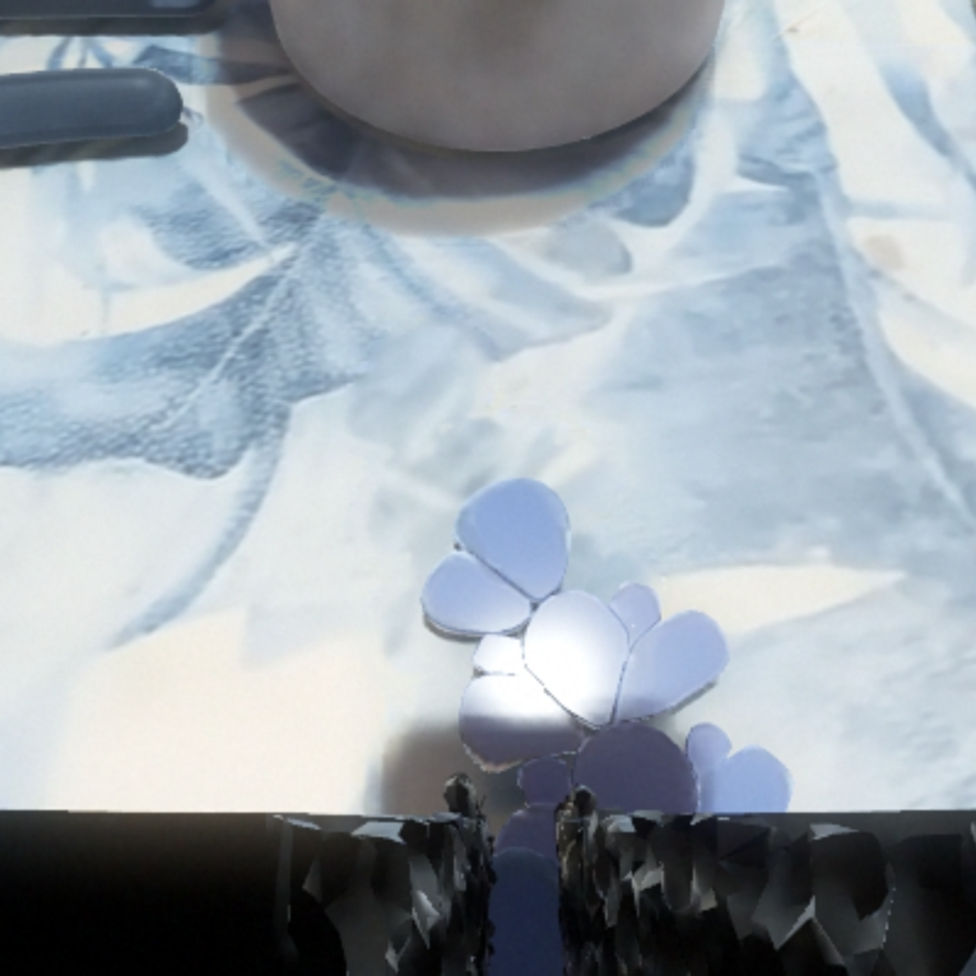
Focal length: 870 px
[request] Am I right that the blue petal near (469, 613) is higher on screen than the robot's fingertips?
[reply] Yes.
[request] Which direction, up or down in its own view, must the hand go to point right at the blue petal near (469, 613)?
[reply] Up.
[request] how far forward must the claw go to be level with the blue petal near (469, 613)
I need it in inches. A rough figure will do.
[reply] 2 inches.
